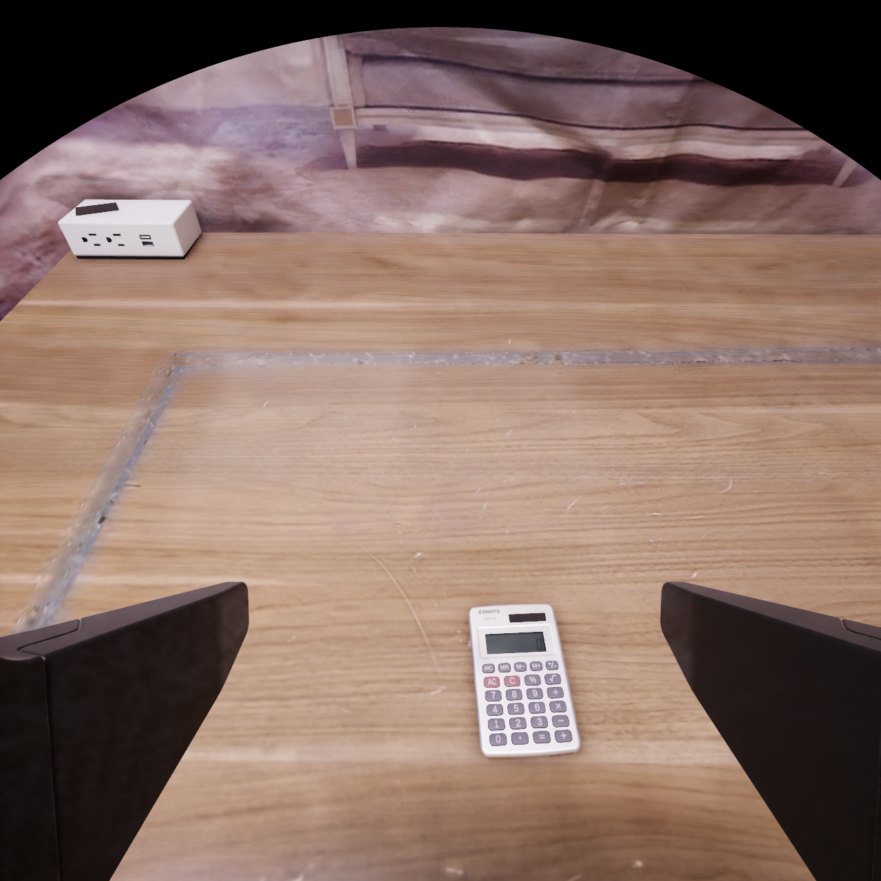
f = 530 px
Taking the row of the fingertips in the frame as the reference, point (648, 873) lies below it.
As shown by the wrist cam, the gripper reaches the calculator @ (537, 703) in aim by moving down.
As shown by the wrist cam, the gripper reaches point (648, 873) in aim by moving down.
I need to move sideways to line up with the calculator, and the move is 5.3 cm to the right.
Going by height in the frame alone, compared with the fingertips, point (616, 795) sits lower.
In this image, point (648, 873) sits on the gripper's right.
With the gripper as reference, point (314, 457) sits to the left.
